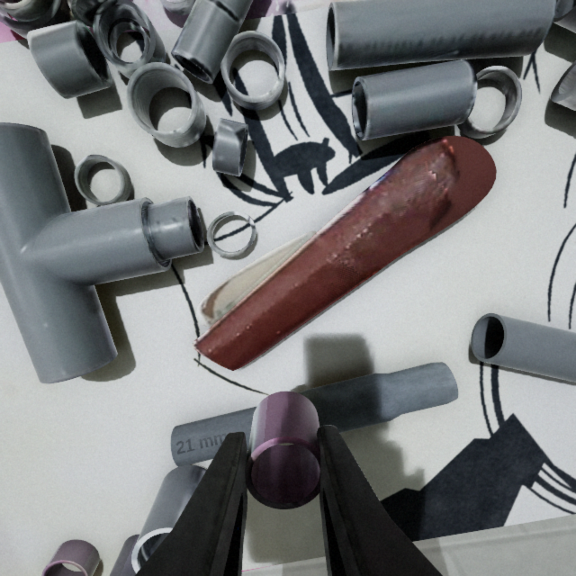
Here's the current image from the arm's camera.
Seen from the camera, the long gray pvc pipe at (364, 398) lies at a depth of 17.0 centimetres.
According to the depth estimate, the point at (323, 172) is 16.8 centimetres from the camera.
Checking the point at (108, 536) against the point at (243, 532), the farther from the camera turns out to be the point at (108, 536).
